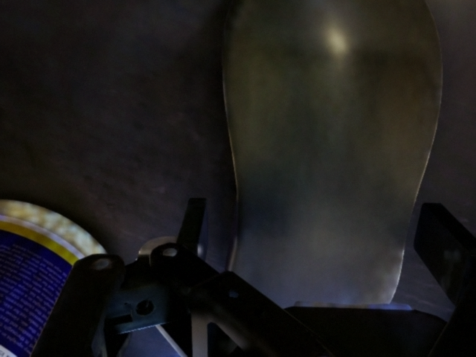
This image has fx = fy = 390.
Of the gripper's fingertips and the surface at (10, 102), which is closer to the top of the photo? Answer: The surface at (10, 102)
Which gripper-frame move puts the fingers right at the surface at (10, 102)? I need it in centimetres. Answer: 12.9 centimetres to the left, 4.3 centimetres up, 1.2 centimetres forward
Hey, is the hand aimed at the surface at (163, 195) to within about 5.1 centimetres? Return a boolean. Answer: False
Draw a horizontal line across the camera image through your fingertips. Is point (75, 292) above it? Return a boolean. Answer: False
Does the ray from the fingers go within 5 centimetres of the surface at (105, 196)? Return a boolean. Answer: False
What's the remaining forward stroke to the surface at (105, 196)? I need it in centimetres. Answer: About 1.3 centimetres
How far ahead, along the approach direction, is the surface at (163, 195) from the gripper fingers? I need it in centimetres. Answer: About 1.3 centimetres
